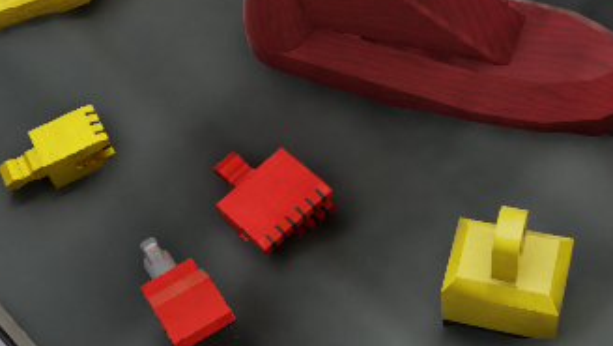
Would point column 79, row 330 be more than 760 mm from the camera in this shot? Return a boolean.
False
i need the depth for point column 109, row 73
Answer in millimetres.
I'd say 572 mm.
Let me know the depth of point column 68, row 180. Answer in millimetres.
549 mm, roughly.
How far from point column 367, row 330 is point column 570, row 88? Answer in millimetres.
Roughly 138 mm.
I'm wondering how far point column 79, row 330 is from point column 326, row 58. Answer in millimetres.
Looks like 166 mm.
